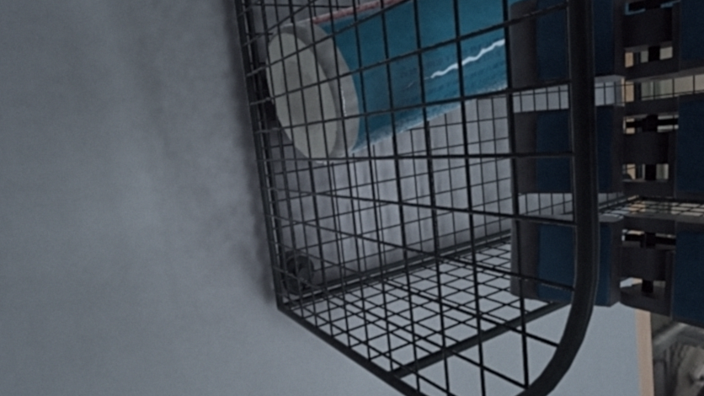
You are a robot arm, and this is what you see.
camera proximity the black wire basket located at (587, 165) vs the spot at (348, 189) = the black wire basket located at (587, 165)
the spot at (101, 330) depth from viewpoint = 0.194 meters
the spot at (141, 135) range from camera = 0.198 meters
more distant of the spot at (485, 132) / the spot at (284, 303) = the spot at (485, 132)
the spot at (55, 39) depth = 0.179 meters
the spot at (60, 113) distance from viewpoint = 0.181 meters
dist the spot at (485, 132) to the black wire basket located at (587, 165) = 0.230 meters
